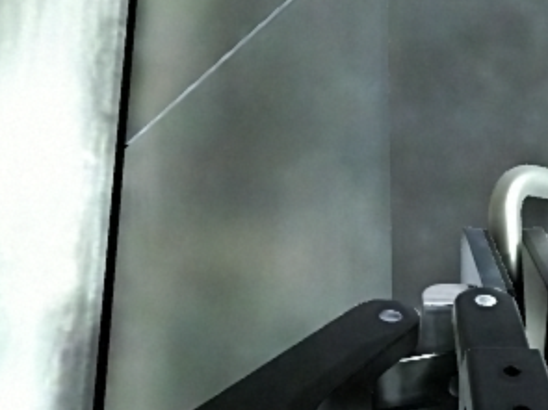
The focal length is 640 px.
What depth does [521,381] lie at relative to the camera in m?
0.09

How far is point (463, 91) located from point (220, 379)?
1.102ft

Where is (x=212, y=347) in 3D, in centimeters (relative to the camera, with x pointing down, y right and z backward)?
(10.9, -4.5, -50.4)

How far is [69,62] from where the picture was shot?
32.40 inches

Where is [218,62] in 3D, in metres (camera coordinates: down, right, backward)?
(-0.124, -0.046, -0.571)

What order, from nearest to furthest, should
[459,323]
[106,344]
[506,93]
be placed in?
1. [459,323]
2. [506,93]
3. [106,344]

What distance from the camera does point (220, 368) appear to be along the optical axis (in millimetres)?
487

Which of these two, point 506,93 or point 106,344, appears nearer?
point 506,93

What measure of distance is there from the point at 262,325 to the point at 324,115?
14.5 centimetres

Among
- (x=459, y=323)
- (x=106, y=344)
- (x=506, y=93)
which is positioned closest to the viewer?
(x=459, y=323)

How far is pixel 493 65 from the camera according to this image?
0.655 ft

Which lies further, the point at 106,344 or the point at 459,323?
the point at 106,344

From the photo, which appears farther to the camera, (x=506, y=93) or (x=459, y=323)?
(x=506, y=93)

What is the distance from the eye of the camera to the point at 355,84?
14.42 inches

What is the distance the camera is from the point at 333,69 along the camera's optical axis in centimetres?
39.1

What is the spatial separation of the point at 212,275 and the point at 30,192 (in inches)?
13.70

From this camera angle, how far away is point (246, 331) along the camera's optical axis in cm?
45.5

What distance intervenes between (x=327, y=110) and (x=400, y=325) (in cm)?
29.0

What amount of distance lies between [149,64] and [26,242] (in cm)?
24.2

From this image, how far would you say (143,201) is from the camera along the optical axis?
28.19 inches

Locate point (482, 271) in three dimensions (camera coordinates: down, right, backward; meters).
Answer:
(0.014, 0.045, -0.134)

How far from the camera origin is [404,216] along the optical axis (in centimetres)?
23.2

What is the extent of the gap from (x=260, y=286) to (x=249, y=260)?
2.7 centimetres
